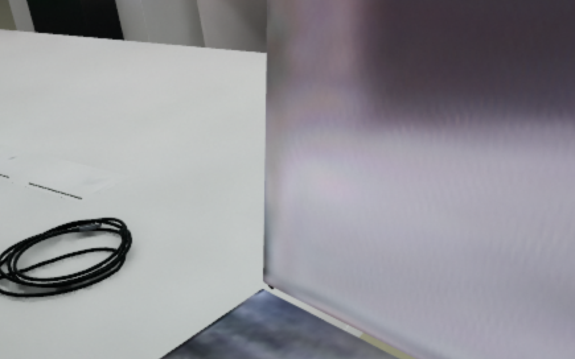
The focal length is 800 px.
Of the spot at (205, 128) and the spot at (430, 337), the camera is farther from the spot at (205, 128).
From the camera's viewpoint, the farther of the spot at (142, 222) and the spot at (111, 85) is the spot at (111, 85).
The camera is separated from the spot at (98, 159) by 114.9 cm.
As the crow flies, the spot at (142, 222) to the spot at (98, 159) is 23.6 cm.
